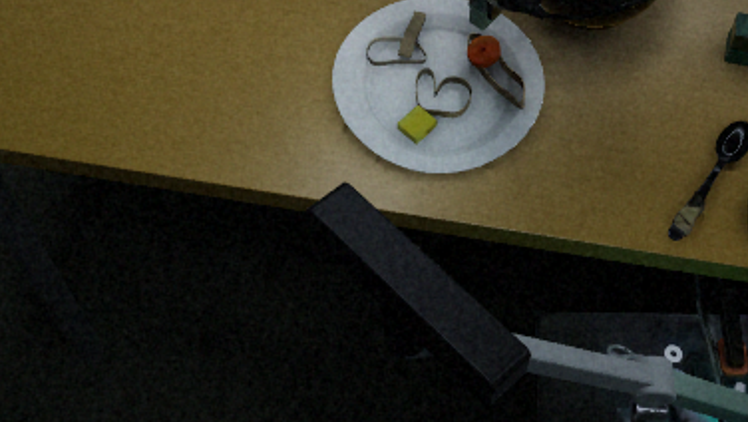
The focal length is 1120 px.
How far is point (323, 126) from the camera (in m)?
1.191
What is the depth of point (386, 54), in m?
1.239
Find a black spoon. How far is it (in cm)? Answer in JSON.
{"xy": [739, 132], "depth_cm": 116.4}
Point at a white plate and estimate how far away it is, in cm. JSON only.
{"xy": [492, 116], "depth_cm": 119.0}
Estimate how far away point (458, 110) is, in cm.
119.6
